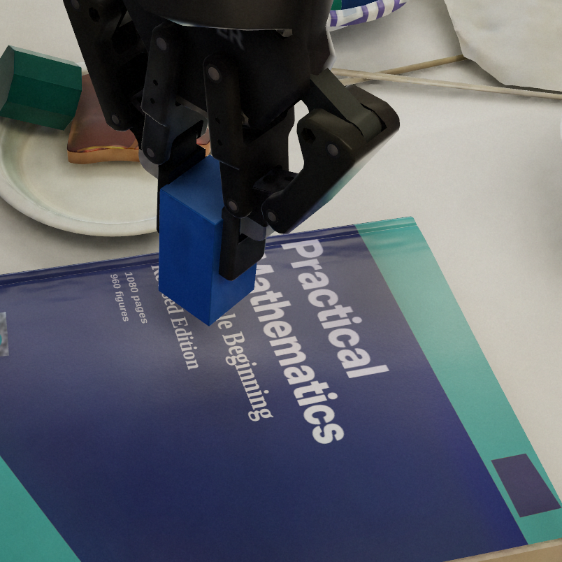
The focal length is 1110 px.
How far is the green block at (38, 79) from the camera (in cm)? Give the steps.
Real size ≈ 3.9 cm
Edges: (28, 122), (45, 54)
Size in the image = √((45 - 28)² + (122 - 54)²) = 70 px
Depth = focal length × real size / size in the image = 1110 × 3.9 / 70 = 61.8 cm
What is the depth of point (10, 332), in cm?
48.8
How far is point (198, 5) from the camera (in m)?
0.335
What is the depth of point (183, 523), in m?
0.423
